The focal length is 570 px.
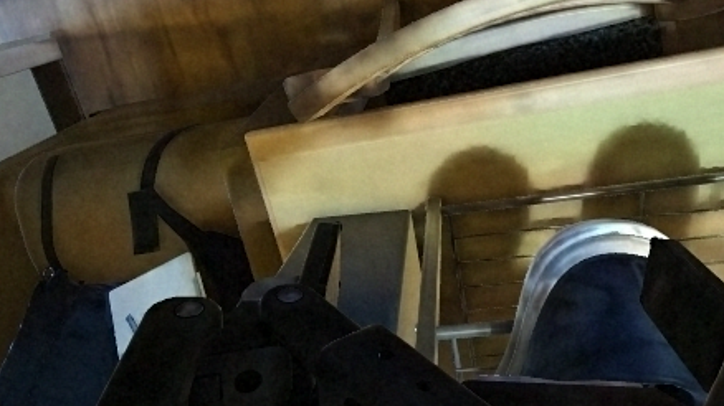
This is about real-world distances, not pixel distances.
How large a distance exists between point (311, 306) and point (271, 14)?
129.9 cm

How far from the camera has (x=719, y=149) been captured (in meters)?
0.553

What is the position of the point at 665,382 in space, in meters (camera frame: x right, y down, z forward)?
(0.139, 0.081, 0.264)

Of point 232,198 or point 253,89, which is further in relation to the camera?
point 253,89

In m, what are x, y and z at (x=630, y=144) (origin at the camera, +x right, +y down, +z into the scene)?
(0.273, -0.061, 0.564)

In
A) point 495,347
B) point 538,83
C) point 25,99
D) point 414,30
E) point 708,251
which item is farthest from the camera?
point 25,99

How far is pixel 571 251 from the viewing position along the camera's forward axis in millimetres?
333

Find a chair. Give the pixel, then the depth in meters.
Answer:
(645,12), 0.779 meters

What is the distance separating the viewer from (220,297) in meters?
1.043

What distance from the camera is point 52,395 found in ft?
3.189

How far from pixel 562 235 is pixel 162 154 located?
33.40 inches

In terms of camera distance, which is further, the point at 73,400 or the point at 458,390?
the point at 73,400

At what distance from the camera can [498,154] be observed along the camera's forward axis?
1.935 feet

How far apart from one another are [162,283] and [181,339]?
1.016 metres

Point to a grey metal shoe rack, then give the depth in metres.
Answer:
(427, 296), 0.457 metres

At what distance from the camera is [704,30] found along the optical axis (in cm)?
118.3

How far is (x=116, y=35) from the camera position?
1.388 meters

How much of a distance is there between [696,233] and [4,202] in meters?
1.130

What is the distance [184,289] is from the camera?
103.7 cm
